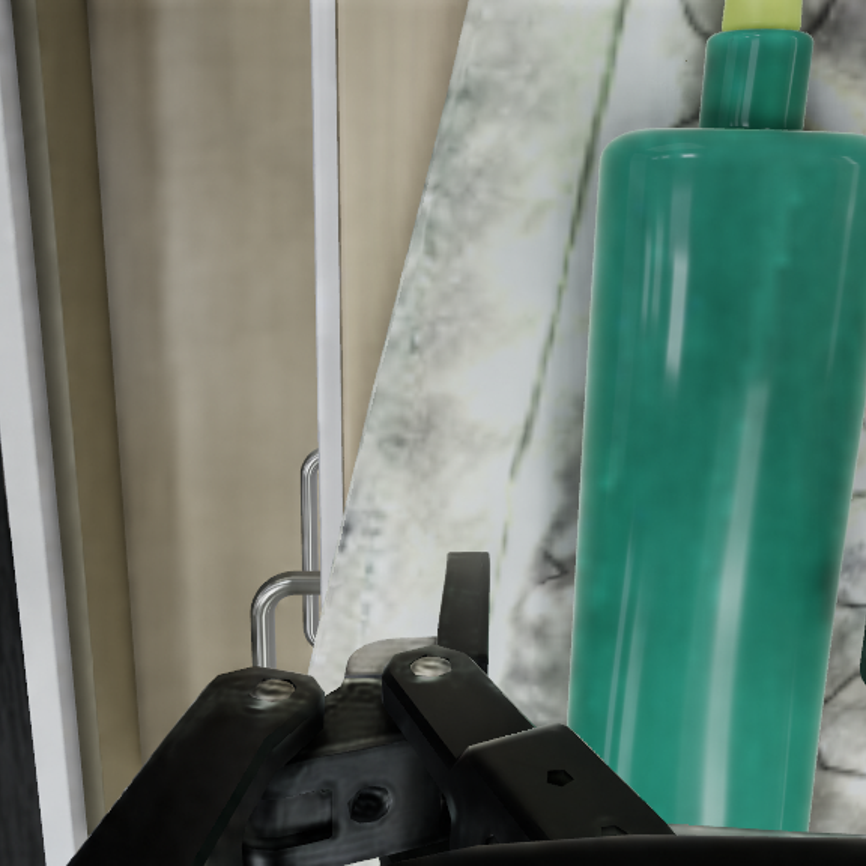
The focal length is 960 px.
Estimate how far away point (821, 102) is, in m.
0.17
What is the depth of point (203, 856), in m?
0.09
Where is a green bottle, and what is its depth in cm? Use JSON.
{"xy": [785, 305], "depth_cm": 14.5}
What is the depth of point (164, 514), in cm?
63.6
